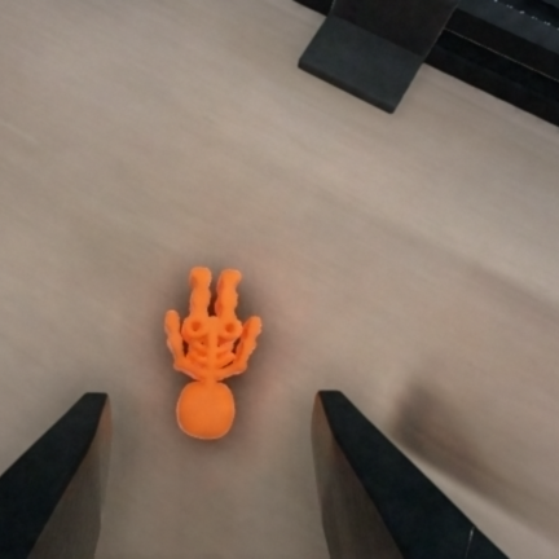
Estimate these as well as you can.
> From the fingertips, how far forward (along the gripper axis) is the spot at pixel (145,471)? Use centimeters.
~0.7 centimeters
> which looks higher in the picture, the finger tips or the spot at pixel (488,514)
The finger tips
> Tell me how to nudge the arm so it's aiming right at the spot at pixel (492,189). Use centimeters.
Right 7.1 centimeters, up 2.3 centimeters
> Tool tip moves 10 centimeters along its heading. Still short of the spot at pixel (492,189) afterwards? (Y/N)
N
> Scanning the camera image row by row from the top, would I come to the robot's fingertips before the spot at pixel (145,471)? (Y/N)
Y
